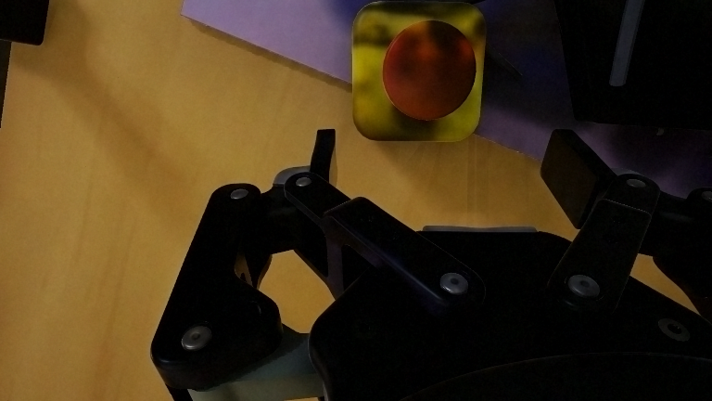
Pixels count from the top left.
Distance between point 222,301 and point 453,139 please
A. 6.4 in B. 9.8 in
A
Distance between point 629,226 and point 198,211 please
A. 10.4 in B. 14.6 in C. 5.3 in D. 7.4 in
A
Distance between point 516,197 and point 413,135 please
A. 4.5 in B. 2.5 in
A
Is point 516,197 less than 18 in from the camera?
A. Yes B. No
A
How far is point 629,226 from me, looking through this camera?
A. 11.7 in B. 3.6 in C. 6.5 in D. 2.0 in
B
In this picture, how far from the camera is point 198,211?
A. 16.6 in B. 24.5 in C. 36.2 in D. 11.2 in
D
